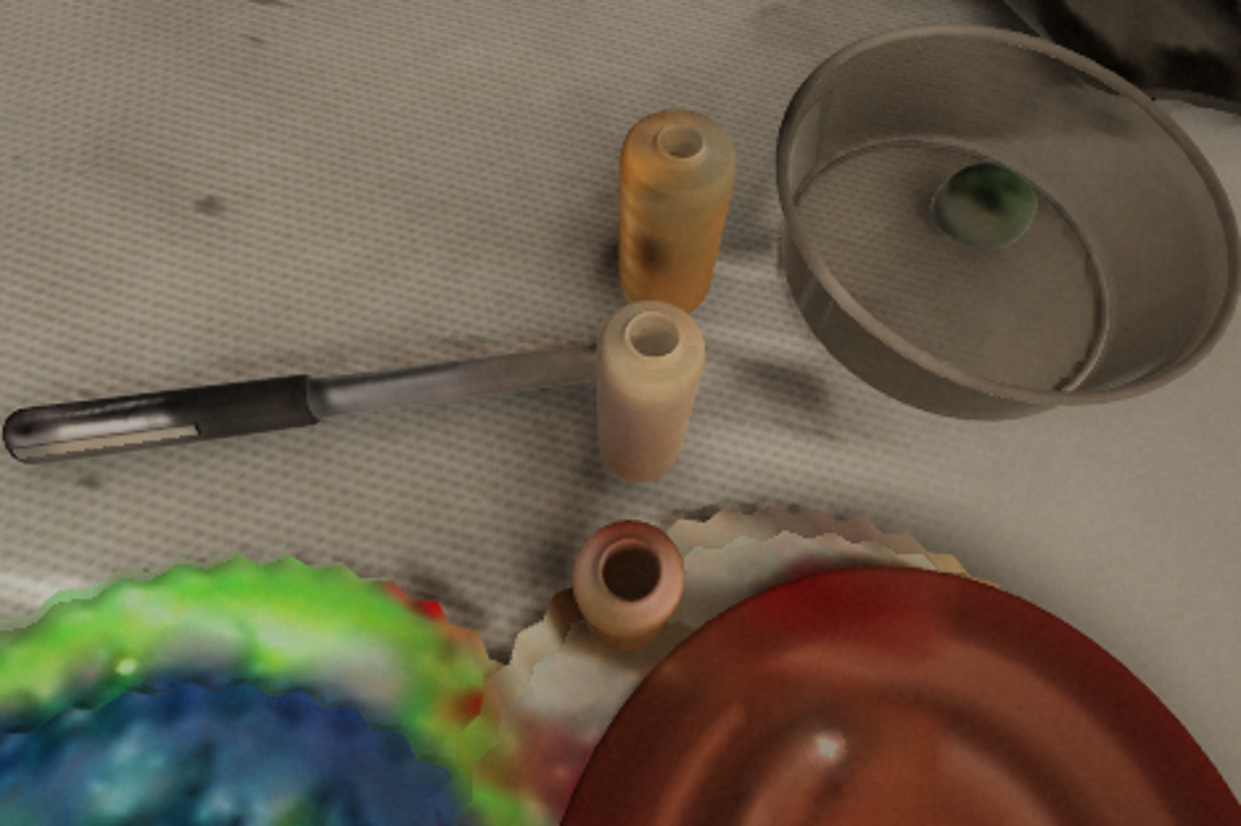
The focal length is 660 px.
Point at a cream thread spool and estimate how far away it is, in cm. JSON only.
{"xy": [650, 376], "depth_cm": 11.8}
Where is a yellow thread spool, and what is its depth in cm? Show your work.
Location: (698, 183)
Opposite edges: (620, 199), (725, 218)
Apparent span = √((725 − 620)² + (218 − 199)²) = 107 px
Real span ≈ 2.4 cm
Distance = focal length × real span ÷ apparent span = 660 × 2.4 ÷ 107 = 14.8 cm
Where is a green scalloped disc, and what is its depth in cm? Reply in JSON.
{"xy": [281, 605], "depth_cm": 14.8}
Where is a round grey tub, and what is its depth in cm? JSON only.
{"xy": [1115, 199], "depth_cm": 20.4}
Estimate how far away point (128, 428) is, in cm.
15.2
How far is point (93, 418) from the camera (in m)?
0.151
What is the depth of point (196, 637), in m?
0.144
